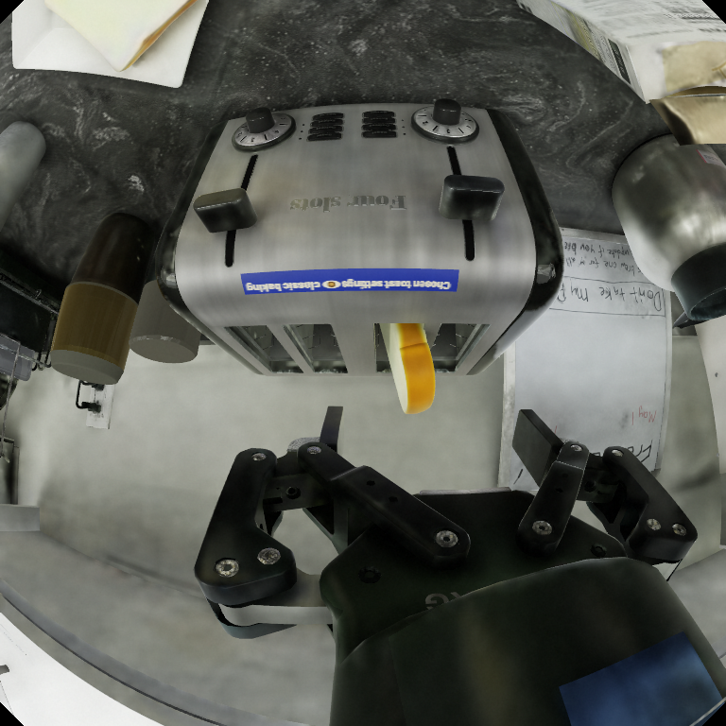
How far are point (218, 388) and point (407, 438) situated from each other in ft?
0.96

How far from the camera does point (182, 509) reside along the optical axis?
17.31 inches

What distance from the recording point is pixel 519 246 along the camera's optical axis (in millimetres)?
179

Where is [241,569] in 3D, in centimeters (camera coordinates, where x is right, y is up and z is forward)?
(-2.7, -4.6, 6.3)

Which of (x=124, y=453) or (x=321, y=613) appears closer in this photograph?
(x=321, y=613)

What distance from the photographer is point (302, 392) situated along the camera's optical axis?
0.48 m

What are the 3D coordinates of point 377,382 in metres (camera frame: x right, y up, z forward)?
(0.020, -0.027, 0.471)

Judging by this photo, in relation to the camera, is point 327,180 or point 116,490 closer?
point 327,180

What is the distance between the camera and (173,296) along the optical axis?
0.20 m

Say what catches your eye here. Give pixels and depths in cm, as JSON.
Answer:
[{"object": "bread slice", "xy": [396, 337], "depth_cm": 24.4}, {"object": "silver toaster", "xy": [394, 196], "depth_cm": 18.9}, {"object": "dark brown container", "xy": [133, 245], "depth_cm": 34.5}, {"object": "black dish rack", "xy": [36, 309], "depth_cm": 41.1}]

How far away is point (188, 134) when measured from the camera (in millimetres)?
252

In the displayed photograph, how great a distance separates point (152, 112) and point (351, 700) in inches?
15.38

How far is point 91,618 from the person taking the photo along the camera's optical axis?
23.1 centimetres

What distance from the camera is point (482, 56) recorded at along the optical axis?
0.18 meters

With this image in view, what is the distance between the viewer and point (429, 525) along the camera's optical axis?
0.07 m

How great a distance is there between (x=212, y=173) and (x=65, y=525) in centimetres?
70.6

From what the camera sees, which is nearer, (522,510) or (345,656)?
(345,656)

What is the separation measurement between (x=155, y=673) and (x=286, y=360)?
14.23 inches
